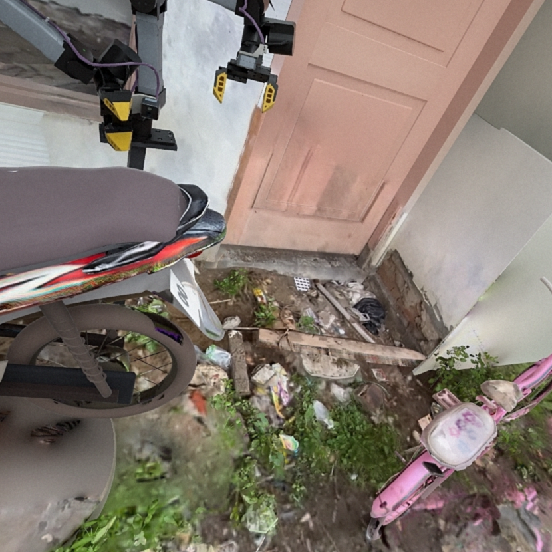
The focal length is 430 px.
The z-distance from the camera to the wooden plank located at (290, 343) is 6.1 ft.
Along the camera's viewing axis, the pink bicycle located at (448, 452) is 4.1 ft out.
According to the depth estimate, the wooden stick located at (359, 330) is 6.9 ft from the camera.
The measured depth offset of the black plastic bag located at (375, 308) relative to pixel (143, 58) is 4.0 ft.
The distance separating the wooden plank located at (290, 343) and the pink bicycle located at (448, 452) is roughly 2.5 ft.
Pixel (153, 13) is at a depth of 3.3 ft.
